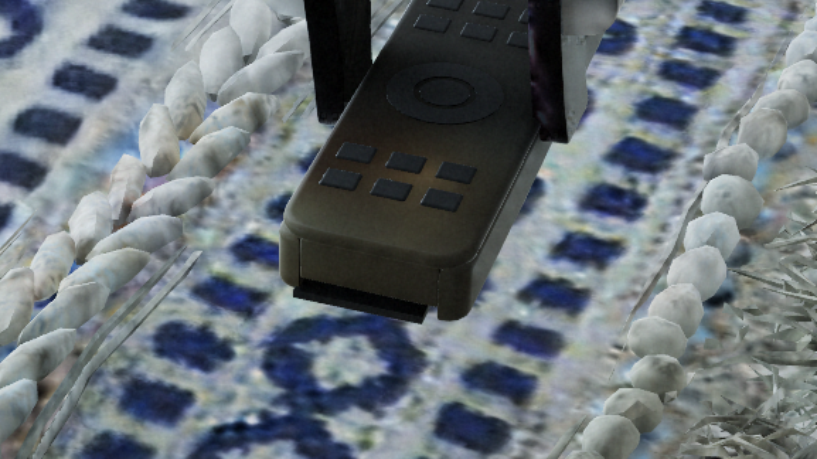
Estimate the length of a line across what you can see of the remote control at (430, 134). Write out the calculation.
Actual size ≈ 4.4 cm
Opposite edges: (352, 95), (532, 185)
Apparent size = √((532 - 352)² + (185 - 95)²) = 201 px
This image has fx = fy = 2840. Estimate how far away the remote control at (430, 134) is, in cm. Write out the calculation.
Distance from the camera = focal length × actual size / apparent size = 2840 × 4.4 / 201 = 62.2 cm
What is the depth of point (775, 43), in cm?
81.3
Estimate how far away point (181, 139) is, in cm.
75.1
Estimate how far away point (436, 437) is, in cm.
66.1
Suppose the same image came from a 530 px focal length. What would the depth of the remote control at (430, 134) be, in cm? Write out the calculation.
Distance from the camera = focal length × actual size / apparent size = 530 × 4.4 / 201 = 11.6 cm
